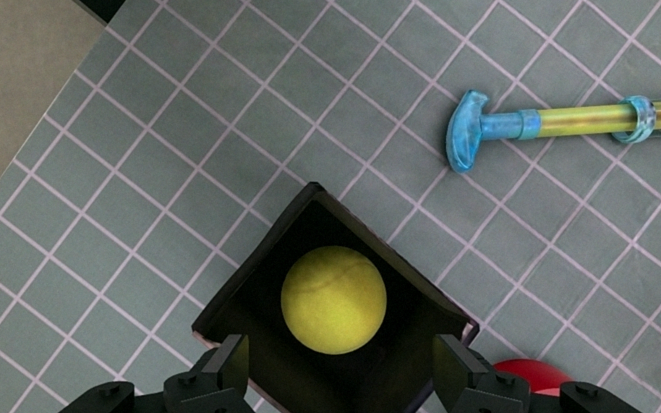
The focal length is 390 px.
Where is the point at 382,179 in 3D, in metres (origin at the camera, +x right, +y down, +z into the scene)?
(0.038, -0.020, 0.285)

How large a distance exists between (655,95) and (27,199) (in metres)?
0.47

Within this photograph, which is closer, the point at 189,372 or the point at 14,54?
the point at 189,372

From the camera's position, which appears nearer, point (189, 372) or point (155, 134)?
point (189, 372)

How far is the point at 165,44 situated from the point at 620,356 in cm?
40.7

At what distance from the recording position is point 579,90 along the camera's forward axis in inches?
11.31

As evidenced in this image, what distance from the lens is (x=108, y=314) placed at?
283 millimetres

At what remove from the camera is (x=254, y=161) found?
0.28 meters

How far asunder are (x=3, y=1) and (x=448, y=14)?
124.2cm

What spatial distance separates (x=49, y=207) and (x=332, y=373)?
241 mm

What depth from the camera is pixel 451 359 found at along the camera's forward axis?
0.423ft

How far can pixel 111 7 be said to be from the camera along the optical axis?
0.41 m

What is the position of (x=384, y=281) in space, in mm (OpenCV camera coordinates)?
(40, 55, 284)

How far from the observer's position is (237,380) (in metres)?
0.13

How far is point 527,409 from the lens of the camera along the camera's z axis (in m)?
0.10

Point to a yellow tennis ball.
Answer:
(330, 291)

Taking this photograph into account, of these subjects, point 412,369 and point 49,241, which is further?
point 49,241

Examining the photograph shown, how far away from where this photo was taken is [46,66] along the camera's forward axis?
1.00 meters
